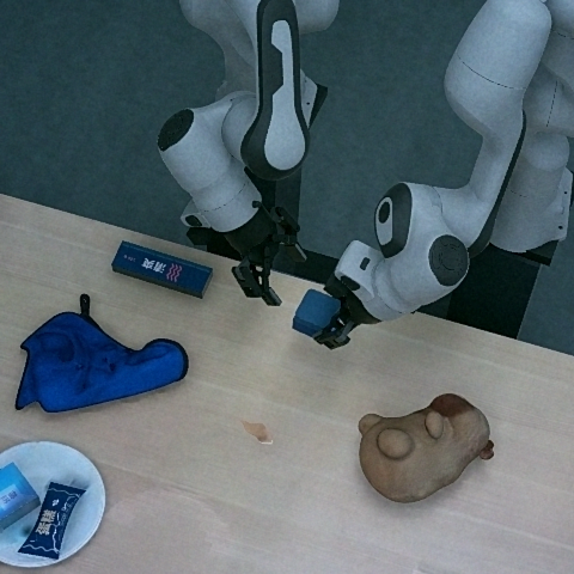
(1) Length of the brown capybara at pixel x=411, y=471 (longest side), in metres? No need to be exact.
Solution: 0.2 m.
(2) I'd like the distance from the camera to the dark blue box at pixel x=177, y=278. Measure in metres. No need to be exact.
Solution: 2.4 m.
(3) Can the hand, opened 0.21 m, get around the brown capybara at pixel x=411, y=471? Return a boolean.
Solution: True
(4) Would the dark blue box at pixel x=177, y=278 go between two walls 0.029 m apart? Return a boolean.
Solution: False
